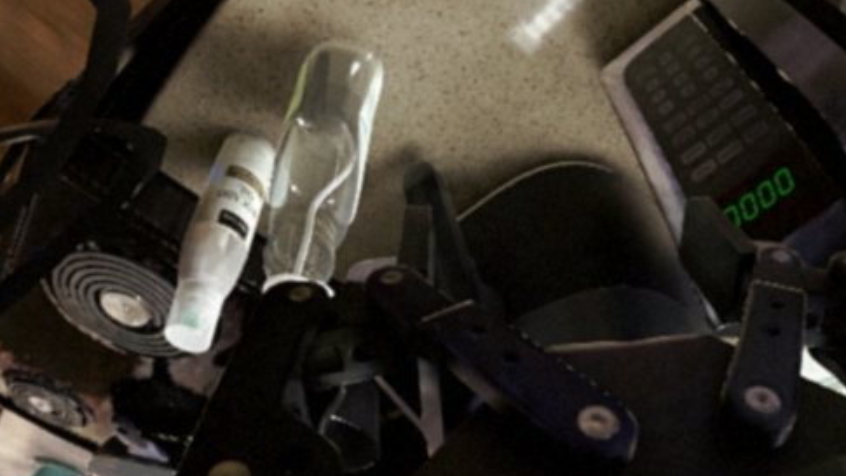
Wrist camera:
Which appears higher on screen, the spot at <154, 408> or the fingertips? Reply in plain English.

The fingertips are higher in the picture.

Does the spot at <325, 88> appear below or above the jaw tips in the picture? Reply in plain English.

In the picture, the spot at <325, 88> is above the jaw tips.

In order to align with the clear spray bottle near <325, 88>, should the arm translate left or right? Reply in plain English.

From the hand's current position, the clear spray bottle near <325, 88> is to the left.

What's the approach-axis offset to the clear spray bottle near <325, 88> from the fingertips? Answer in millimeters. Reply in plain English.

Along the tool axis, the clear spray bottle near <325, 88> sits beyond the tool tip by 214 millimeters.

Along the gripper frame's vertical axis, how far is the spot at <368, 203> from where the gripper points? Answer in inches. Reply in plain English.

For the arm to point straight at the spot at <368, 203>, its up/down shift in the end effector's frame is 5.8 inches down.

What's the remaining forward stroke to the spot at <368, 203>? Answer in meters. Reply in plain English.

To be level with the spot at <368, 203>, the gripper must still advance 0.362 meters.

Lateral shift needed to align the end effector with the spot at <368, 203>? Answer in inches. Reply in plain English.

The left-right offset of the spot at <368, 203> with respect to the end effector is 4.6 inches to the left.

